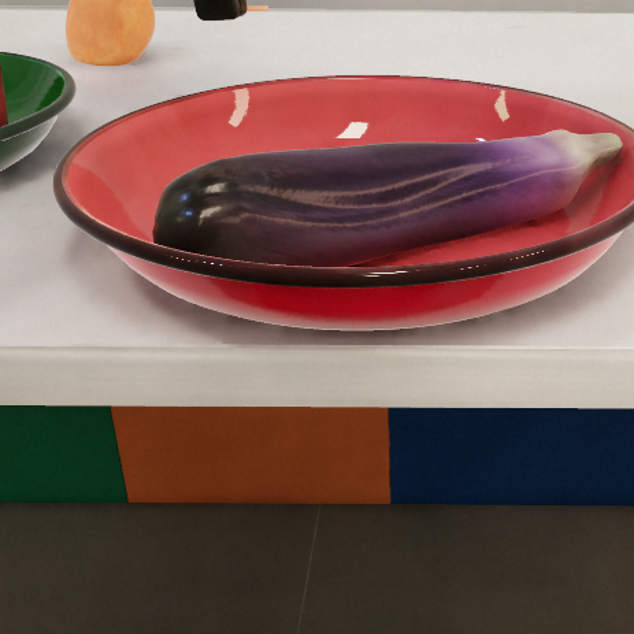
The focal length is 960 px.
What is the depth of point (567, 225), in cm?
41.7
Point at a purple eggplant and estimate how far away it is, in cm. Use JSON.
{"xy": [271, 199], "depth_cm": 34.3}
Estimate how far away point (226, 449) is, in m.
1.07
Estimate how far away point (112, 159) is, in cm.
41.9
